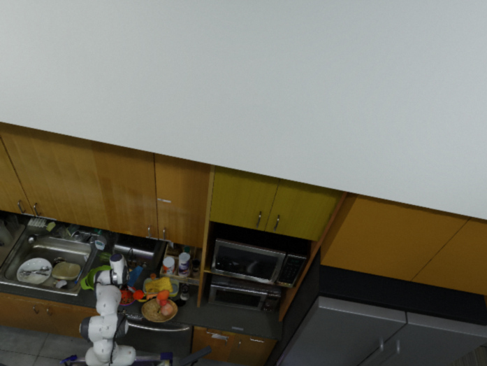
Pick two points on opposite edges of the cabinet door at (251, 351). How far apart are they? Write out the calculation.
Real span ≈ 30.0 cm
Opposite edges: (231, 348), (269, 355)
Span in pixels = sqrt((269 - 231)^2 + (355 - 348)^2) = 39 px
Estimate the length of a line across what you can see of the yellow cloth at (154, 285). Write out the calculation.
Real span ≈ 17.7 cm
Opposite edges: (145, 286), (171, 284)
Span in pixels = sqrt((171 - 145)^2 + (286 - 284)^2) = 26 px
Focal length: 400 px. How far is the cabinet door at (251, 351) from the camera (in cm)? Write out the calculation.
Depth = focal length * real span / span in pixels = 400 * 30.0 / 39 = 307.7 cm
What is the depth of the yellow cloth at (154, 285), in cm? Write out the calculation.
Depth = focal length * real span / span in pixels = 400 * 17.7 / 26 = 272.3 cm
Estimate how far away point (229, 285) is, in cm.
260.2
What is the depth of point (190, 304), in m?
2.76
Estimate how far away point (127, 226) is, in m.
2.42
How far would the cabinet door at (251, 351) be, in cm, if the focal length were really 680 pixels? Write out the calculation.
Depth = focal length * real span / span in pixels = 680 * 30.0 / 39 = 523.1 cm
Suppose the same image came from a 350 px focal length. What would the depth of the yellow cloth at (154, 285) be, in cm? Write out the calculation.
Depth = focal length * real span / span in pixels = 350 * 17.7 / 26 = 238.3 cm
